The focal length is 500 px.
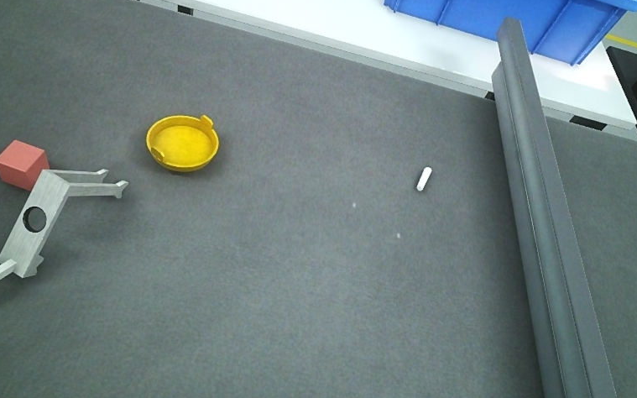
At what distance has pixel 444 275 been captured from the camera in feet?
2.07

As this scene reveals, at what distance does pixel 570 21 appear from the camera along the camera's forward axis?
1.07 meters

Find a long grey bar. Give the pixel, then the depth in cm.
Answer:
(561,259), 58.4 cm

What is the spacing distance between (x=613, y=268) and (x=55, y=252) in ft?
2.38

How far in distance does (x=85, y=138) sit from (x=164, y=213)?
15.1 centimetres

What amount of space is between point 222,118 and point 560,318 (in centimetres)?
49.7

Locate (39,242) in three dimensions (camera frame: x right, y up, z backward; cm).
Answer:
(-27.1, -4.2, -48.3)

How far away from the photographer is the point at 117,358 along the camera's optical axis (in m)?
0.48

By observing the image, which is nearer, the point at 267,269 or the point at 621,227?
the point at 267,269

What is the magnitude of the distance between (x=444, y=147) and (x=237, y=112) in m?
0.32

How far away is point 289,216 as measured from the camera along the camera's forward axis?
628 mm

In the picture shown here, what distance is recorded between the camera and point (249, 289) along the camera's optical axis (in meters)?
0.56

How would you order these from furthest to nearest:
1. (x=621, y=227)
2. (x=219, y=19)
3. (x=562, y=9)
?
1. (x=219, y=19)
2. (x=562, y=9)
3. (x=621, y=227)

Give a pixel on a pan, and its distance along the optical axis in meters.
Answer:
[180,140], 0.640 meters

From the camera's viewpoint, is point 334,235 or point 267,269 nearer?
point 267,269

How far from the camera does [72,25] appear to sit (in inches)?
29.18

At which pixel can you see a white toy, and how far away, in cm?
(56, 188), 47.9 cm

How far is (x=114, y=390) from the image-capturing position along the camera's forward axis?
0.46m

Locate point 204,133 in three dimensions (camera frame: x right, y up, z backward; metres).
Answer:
(-0.151, 0.087, -0.657)

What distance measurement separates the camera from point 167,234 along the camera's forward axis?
573mm
